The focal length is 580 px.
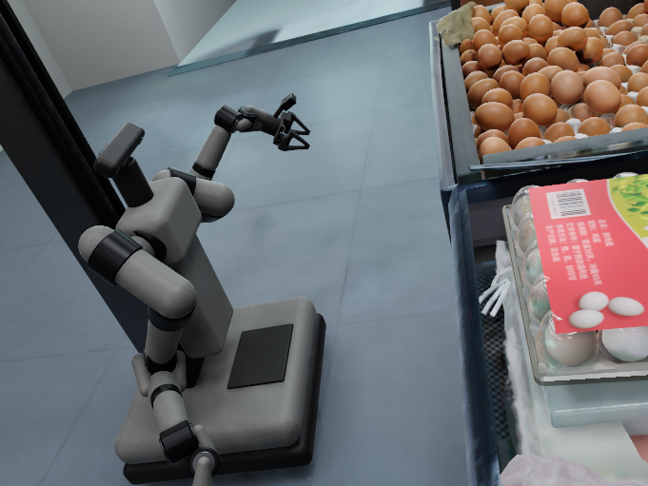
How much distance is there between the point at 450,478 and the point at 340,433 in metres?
0.309

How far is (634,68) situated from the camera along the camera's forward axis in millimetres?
942

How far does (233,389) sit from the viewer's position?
1.437 m

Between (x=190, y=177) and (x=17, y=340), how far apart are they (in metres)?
1.333

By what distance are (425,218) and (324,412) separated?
888 millimetres

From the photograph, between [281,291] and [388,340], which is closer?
[388,340]

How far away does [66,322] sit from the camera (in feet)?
7.412

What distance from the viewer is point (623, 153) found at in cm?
63.3

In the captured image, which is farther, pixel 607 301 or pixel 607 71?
pixel 607 71

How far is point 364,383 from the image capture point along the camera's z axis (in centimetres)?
158.6

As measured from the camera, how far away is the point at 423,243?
6.630 ft

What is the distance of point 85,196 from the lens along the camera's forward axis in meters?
1.202

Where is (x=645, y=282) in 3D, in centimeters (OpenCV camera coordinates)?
(25.0, 3.1, 44.2)

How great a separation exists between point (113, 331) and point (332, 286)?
0.826 metres

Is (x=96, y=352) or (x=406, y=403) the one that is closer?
(x=406, y=403)

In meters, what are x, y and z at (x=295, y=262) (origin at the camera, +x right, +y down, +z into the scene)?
(-0.106, 0.071, 2.150)

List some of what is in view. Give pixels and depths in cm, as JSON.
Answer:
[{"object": "olive-beige cloth", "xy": [459, 30], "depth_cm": 106.1}]

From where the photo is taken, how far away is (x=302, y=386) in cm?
142.1
